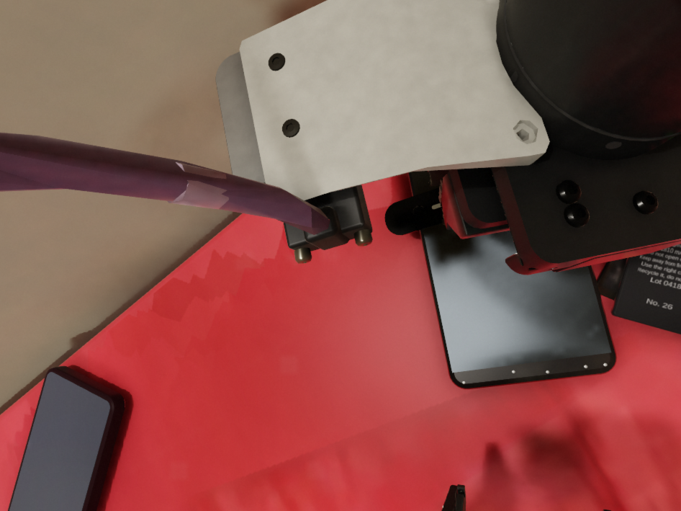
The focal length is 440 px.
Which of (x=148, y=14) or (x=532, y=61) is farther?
(x=148, y=14)

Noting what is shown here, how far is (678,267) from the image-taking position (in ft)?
0.660

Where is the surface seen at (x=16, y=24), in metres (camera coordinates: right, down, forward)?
(-0.109, -0.078, 0.148)

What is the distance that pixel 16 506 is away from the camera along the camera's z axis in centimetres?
31.5

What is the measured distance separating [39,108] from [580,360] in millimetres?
259

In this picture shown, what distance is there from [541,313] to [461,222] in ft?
0.362

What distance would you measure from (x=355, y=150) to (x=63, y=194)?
0.596 feet

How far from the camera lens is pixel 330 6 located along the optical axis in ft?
0.386

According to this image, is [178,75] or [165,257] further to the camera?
[165,257]

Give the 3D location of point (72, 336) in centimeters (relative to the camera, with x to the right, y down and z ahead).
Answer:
(-21.5, 6.4, 34.8)

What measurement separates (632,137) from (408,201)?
0.414ft

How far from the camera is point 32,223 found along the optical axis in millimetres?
226

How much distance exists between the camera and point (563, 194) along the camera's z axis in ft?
0.351

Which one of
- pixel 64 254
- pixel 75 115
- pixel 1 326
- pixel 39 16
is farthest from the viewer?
pixel 1 326

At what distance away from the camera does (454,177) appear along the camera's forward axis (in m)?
0.132

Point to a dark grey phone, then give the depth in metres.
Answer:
[57, 442], 0.308 metres

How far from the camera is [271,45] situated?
12.1 centimetres

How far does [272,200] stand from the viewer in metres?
0.089
